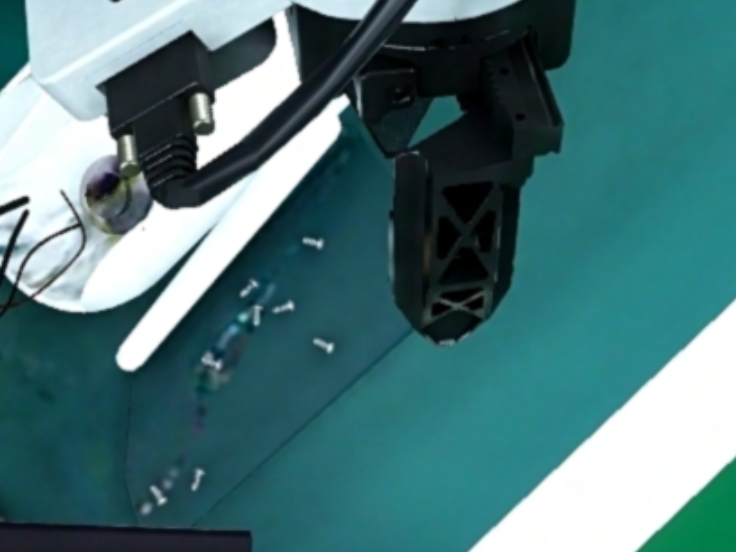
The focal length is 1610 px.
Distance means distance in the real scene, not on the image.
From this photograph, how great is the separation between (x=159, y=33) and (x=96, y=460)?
10.80 inches

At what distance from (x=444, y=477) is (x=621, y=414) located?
2.60 inches

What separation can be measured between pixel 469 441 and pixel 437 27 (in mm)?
258

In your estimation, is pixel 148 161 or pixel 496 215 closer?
pixel 148 161

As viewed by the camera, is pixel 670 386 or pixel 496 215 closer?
pixel 496 215

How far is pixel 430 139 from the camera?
0.345 meters

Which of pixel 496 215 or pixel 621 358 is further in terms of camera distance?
pixel 621 358

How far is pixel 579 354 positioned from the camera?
56.9cm

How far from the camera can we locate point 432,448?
1.858 ft

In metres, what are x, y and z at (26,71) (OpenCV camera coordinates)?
(-0.110, -0.066, 0.518)

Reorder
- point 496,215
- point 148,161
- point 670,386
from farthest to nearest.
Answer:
1. point 670,386
2. point 496,215
3. point 148,161

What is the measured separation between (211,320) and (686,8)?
0.205 m

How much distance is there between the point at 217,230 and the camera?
0.535 meters

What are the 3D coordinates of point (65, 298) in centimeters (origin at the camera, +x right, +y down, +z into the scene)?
(-10.3, 0.8, 54.9)

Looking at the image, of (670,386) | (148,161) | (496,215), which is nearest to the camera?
(148,161)

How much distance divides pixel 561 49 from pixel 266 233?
230mm

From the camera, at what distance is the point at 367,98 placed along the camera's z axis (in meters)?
0.345

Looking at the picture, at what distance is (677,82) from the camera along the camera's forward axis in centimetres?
57.8

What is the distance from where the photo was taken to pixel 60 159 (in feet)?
1.876

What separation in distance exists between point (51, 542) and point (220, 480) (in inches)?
4.46

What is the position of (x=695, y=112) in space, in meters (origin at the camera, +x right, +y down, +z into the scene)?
(0.118, -0.059, 0.577)

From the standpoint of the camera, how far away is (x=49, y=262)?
56.4cm

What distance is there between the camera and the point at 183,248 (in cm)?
53.1
